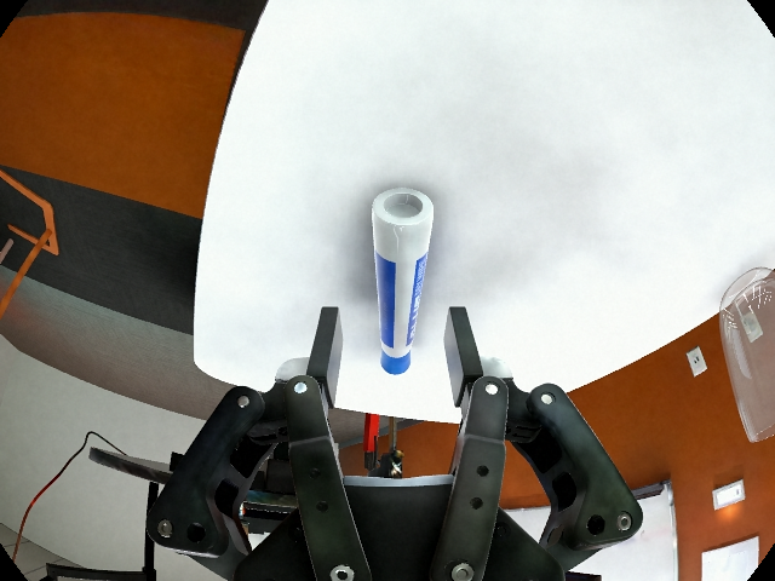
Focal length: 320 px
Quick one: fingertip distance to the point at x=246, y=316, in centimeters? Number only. 8.3
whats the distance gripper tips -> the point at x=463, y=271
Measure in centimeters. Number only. 3.7
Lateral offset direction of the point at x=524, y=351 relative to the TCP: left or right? right
